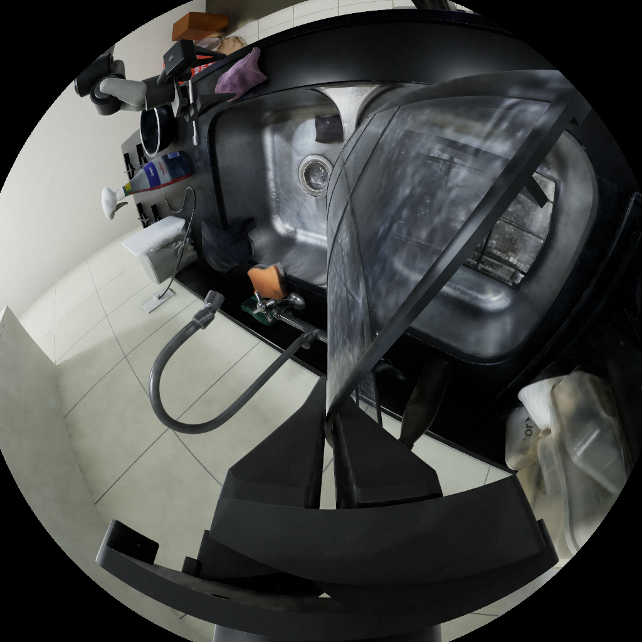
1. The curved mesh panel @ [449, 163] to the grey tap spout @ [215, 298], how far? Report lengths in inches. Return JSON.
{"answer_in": 11.5}
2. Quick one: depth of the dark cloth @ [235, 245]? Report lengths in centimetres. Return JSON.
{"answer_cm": 58.8}
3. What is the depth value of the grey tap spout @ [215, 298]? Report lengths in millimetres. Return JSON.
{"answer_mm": 280}
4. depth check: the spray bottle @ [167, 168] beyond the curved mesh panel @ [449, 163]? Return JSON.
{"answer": true}
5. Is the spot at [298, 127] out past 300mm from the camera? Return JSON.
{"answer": true}
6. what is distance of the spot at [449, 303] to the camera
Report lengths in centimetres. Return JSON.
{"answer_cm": 47.1}
